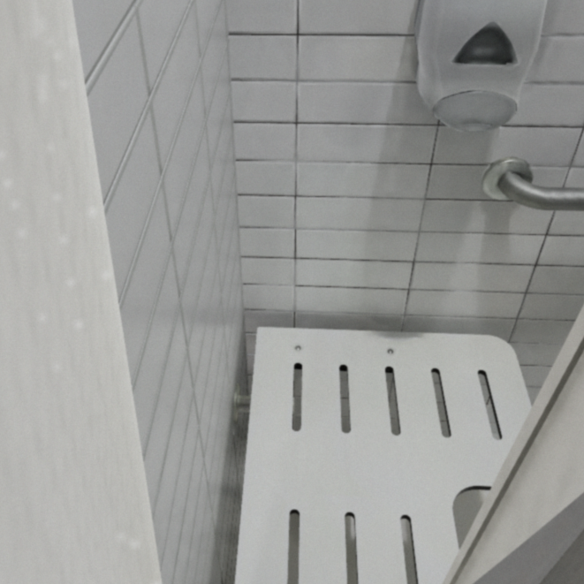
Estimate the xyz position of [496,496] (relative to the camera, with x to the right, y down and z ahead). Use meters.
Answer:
(0.025, 0.025, 0.083)

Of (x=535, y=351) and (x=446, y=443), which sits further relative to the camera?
(x=535, y=351)

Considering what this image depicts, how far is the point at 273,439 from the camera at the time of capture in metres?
1.161

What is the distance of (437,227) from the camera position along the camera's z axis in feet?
3.916

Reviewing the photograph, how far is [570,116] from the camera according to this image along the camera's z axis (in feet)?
3.370

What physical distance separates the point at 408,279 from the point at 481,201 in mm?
220

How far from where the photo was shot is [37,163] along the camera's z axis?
7.5cm

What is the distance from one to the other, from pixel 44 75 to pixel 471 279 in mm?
1264

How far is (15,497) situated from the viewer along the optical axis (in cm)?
6.4

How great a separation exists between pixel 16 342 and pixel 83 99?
0.154 feet

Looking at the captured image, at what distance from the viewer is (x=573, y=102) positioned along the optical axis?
1.011 m

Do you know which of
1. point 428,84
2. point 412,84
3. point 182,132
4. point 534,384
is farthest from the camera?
point 534,384

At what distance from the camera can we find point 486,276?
4.180 feet

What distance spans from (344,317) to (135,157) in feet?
3.118

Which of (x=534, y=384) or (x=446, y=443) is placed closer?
(x=446, y=443)

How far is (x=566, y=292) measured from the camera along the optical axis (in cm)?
129.6

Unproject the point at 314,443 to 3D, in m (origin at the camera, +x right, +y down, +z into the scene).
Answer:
(0.040, 0.268, 1.157)
